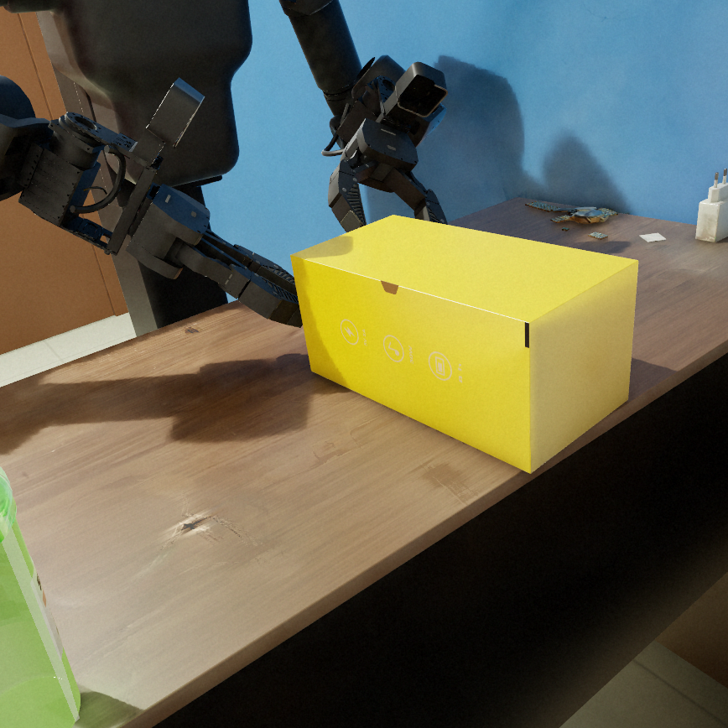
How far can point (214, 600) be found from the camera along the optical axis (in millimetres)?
435

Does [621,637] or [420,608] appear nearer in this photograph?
[420,608]

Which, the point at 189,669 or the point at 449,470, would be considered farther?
the point at 449,470

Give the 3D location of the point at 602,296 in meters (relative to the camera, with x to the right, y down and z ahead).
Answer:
(0.173, -0.049, 0.504)

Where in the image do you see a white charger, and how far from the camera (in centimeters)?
(714, 230), 86.3 centimeters

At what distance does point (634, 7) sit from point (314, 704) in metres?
0.904

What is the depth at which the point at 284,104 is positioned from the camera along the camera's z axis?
65.53 inches

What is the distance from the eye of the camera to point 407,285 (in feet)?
1.755

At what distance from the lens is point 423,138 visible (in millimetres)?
966

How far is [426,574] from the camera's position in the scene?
52.2 centimetres

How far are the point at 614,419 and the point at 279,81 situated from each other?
1.356 m

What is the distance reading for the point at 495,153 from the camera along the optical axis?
1.184m

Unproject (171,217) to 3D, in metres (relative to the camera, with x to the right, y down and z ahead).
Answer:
(-0.173, -0.131, 0.613)

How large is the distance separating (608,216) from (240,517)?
74.3cm

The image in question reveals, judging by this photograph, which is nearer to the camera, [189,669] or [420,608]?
[189,669]

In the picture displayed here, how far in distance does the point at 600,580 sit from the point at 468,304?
0.380 m

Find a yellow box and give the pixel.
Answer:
(413, 306)

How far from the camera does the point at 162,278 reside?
4.034 feet

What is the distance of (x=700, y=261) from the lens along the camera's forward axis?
2.708ft
